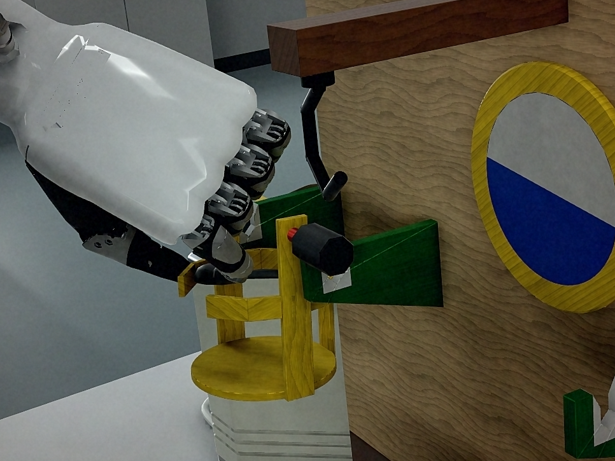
* **camera proximity the holder at <294, 363> vs pixel <202, 332>:** holder at <294, 363>
* **camera-nearest of pixel <67, 401> and pixel <139, 68>:** pixel <139, 68>
* **pixel <311, 227> z-depth (cm):** 49.7
* **pixel <486, 175> z distance from camera (cm):** 48.9
* **camera-to-pixel <428, 11> distance (cm):** 39.4
* **pixel <143, 40> camera depth (cm):** 51.3
* **3D distance between pixel <139, 68> and pixel <428, 11> (cm):** 16.0
